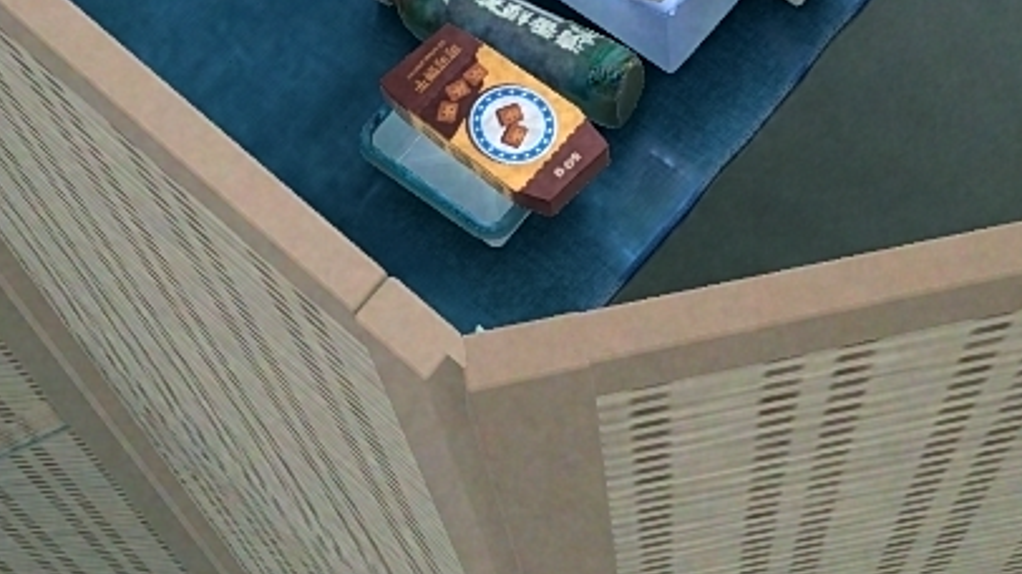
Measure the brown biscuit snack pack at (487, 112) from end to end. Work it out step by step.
Actual span: about 16.3 cm
Edge pixels: (410, 54), (585, 186)
Apparent span = sqrt((585 - 410)^2 + (186 - 54)^2) = 219 px
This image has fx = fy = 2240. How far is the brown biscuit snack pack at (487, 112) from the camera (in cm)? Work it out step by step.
Distance = focal length * actual span / apparent span = 2240 * 16.3 / 219 = 166.7 cm
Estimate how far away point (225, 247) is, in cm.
81.6
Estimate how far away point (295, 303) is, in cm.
79.2
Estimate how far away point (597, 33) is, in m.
1.69
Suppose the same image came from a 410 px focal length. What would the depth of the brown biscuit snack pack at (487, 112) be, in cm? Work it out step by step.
Distance = focal length * actual span / apparent span = 410 * 16.3 / 219 = 30.5 cm
